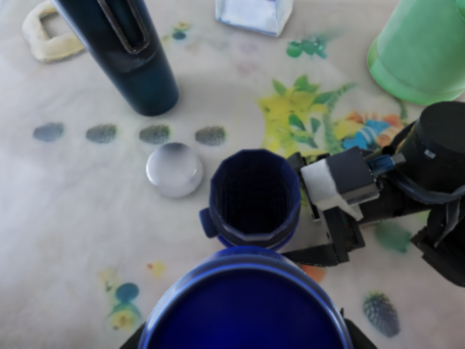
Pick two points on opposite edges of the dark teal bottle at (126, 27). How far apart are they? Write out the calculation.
Actual span ≈ 8.4 cm
Edge pixels: (90, 55), (148, 11)
Apparent span = √((148 - 90)² + (55 - 11)²) = 73 px
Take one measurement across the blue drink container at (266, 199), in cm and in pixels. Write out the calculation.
Actual span ≈ 5.6 cm
Edge pixels: (209, 196), (300, 202)
Apparent span = √((300 - 209)² + (202 - 196)²) = 91 px
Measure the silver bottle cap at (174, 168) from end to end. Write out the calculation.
Actual span ≈ 7.5 cm
Edge pixels: (155, 149), (195, 189)
Apparent span = √((195 - 155)² + (189 - 149)²) = 57 px
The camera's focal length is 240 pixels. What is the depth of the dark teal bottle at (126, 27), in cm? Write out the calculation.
Depth = focal length · actual span / apparent span = 240 · 8.4 / 73 = 27.6 cm
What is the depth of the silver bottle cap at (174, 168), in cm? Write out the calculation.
Depth = focal length · actual span / apparent span = 240 · 7.5 / 57 = 31.6 cm
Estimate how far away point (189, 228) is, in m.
0.317
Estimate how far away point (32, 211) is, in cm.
32.6
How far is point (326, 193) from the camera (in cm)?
17.1
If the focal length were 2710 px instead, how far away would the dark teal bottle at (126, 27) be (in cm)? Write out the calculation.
Depth = focal length · actual span / apparent span = 2710 · 8.4 / 73 = 311.8 cm
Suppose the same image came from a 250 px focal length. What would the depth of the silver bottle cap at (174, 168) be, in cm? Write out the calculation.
Depth = focal length · actual span / apparent span = 250 · 7.5 / 57 = 32.9 cm
